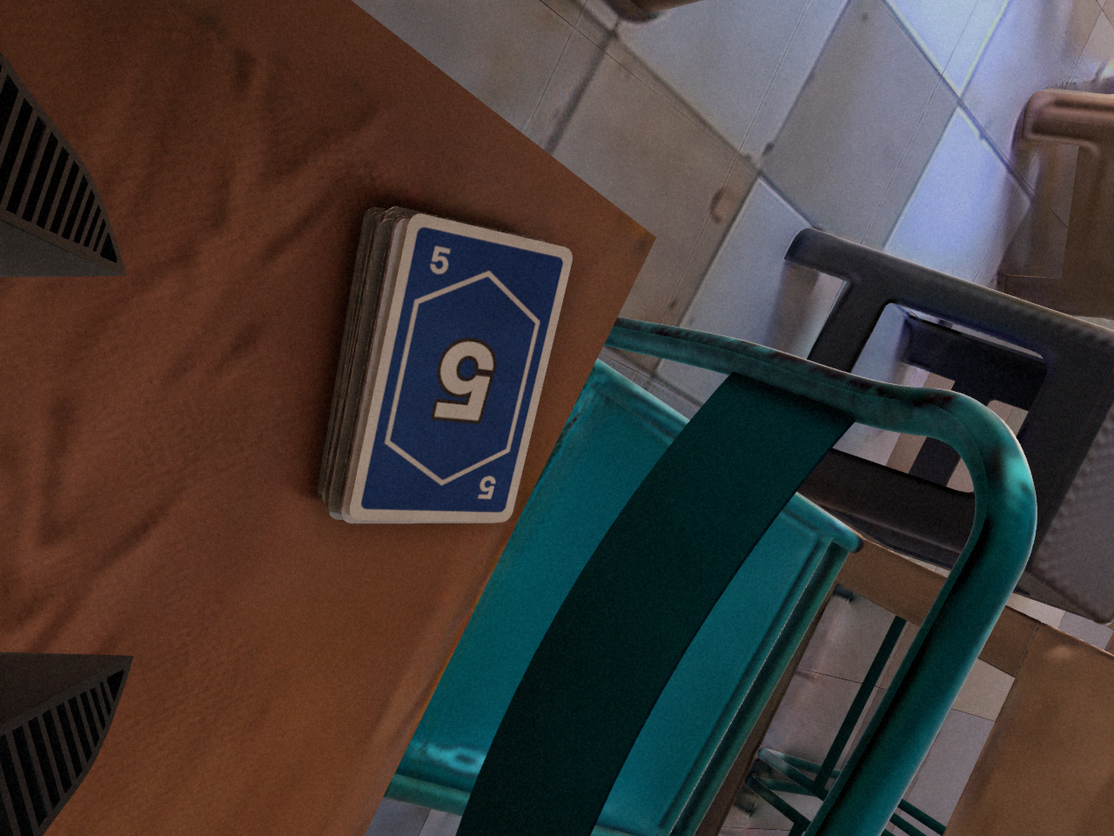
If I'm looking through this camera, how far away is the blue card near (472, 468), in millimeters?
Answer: Around 286 millimeters.
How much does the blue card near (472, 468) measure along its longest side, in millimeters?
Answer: Around 83 millimeters.
